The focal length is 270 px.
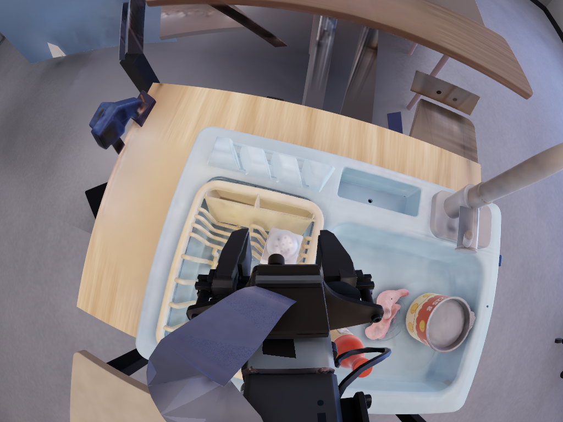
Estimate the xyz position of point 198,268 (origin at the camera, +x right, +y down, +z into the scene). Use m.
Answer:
(-0.097, 0.068, 0.296)

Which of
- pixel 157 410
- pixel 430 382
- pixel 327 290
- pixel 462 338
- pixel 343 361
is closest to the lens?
pixel 327 290

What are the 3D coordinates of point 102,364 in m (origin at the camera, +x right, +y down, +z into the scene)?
(-0.303, 0.259, 0.325)

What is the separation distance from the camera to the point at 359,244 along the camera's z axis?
0.301 m

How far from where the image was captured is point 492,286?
0.797ft

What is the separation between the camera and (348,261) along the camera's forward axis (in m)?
0.143

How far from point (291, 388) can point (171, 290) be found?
20.2 centimetres

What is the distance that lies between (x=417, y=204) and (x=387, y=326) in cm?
14.3

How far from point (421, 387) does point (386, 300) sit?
0.128 m

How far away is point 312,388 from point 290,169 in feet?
0.668

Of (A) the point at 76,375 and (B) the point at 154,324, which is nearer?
(B) the point at 154,324

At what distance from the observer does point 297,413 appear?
58 mm

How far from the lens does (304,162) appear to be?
0.853ft

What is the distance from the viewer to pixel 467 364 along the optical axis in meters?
0.223

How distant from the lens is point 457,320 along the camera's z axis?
243 millimetres

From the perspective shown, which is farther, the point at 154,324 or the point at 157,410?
the point at 157,410

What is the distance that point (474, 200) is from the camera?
202mm
